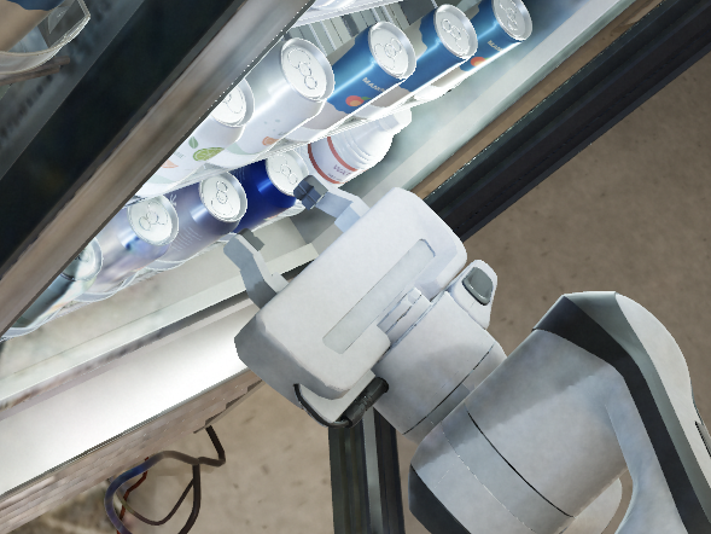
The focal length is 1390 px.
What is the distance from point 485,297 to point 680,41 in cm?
43.6

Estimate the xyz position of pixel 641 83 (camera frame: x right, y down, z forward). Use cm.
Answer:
(26.7, -17.1, 129.8)

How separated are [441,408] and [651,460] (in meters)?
0.212

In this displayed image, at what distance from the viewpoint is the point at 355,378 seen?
0.853 metres

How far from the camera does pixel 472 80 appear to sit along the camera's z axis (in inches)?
54.38

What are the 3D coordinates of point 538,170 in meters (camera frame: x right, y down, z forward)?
(0.185, -0.097, 1.402)

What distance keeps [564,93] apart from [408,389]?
0.525 meters

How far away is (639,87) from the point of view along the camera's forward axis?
130.2cm

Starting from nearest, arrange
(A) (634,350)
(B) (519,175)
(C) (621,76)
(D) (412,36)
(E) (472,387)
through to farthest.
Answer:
(A) (634,350) → (E) (472,387) → (D) (412,36) → (C) (621,76) → (B) (519,175)

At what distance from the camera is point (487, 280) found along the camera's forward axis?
949mm

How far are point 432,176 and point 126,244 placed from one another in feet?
1.314

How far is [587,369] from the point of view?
0.770m

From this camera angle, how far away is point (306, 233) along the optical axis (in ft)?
5.170

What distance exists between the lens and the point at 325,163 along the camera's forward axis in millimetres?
1428

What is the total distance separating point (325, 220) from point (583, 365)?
2.637 feet

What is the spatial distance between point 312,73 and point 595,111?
364 mm

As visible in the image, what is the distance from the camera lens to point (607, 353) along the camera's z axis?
2.509 feet

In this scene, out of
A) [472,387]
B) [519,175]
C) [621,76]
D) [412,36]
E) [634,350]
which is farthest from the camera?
[519,175]

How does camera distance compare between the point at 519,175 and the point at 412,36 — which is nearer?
the point at 412,36

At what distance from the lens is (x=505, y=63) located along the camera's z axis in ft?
4.439

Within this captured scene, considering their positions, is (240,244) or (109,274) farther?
(109,274)

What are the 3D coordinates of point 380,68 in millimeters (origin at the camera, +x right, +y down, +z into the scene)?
(20, -160, 1117)

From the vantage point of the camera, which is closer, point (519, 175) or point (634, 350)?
point (634, 350)
